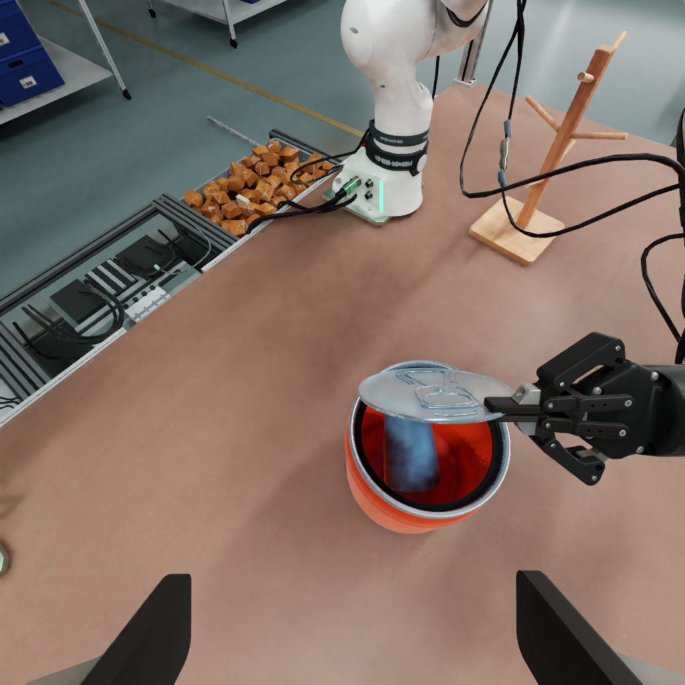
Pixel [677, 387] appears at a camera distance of 27 cm.
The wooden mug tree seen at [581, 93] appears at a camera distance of 57 cm.
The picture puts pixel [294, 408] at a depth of 61 cm.
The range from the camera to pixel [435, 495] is 52 cm.
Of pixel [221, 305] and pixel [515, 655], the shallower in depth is pixel [515, 655].
